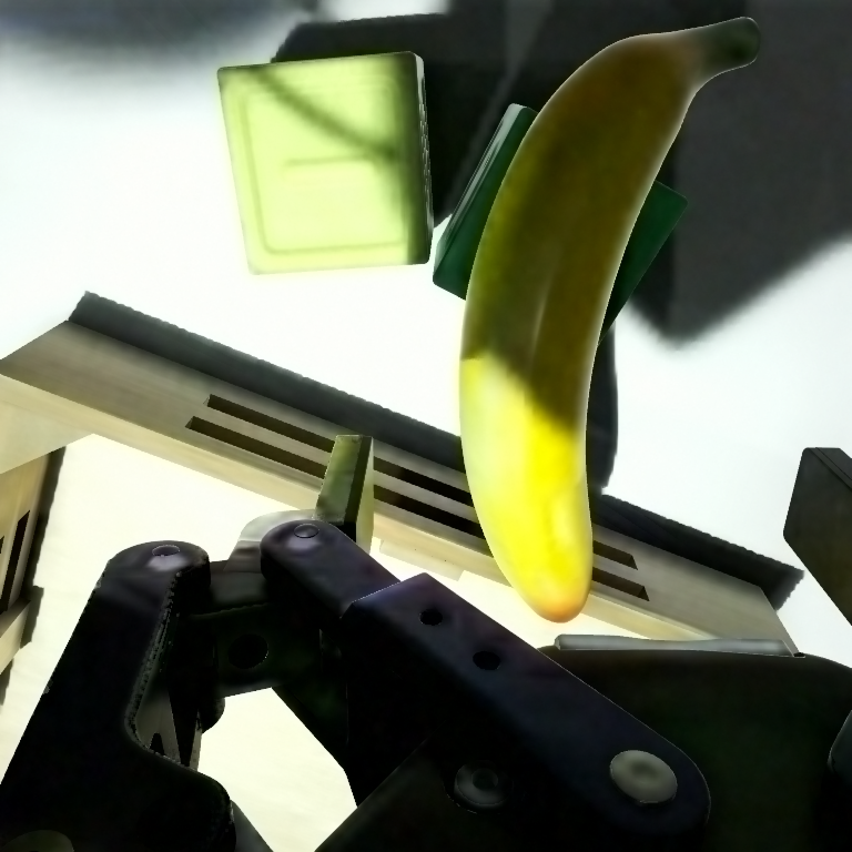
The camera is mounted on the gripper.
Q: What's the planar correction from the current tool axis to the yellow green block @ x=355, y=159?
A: Aligning the claw with the yellow green block @ x=355, y=159 in the gripper frame takes 5.2 cm left and 5.6 cm up.
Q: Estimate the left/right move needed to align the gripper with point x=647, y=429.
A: The left/right gap between the gripper fingers and point x=647, y=429 measures 5.2 cm right.
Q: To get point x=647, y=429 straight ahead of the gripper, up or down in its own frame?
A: For pointing at point x=647, y=429, the required vertical shift in the end effector's frame is down.
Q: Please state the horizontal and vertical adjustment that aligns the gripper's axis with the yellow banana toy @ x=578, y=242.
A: The alignment correction needed for the yellow banana toy @ x=578, y=242 in the tool frame is 0.4 cm right and 4.0 cm up.
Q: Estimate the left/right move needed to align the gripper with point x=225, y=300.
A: The left/right gap between the gripper fingers and point x=225, y=300 measures 10.6 cm left.
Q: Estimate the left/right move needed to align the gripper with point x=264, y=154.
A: The left/right gap between the gripper fingers and point x=264, y=154 measures 7.7 cm left.
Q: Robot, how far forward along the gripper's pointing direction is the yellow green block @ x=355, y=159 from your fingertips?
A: Along the tool axis, the yellow green block @ x=355, y=159 sits beyond the tool tip by 7.1 cm.
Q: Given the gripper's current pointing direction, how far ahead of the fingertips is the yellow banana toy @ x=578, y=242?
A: The approach depth from the fingertips to the yellow banana toy @ x=578, y=242 is about 3.3 cm.
